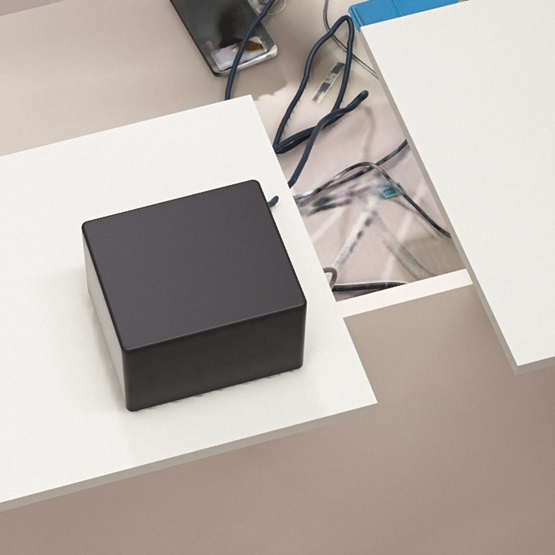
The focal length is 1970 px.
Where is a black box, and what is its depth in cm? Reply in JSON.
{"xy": [166, 280], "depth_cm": 154.8}
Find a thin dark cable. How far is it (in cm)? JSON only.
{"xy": [342, 173], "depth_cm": 198.4}
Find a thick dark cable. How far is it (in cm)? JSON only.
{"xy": [313, 136], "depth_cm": 184.4}
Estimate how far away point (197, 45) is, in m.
2.097
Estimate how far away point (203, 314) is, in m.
1.528
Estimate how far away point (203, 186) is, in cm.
171.5
